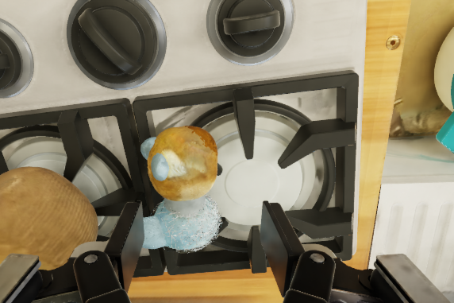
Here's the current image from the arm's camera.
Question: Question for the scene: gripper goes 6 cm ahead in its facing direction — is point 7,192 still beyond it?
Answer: No

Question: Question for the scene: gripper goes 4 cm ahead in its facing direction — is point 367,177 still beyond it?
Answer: Yes

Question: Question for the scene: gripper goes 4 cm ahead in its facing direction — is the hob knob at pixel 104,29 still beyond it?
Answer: Yes

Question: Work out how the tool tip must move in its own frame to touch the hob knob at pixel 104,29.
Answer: Left by 5.5 cm, up by 7.8 cm and forward by 6.4 cm

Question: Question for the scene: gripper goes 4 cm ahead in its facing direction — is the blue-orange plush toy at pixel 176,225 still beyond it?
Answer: No

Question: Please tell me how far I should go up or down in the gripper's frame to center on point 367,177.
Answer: Down by 2.8 cm

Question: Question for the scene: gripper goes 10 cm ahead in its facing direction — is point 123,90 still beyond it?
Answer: No

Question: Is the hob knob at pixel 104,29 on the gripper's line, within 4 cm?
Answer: No

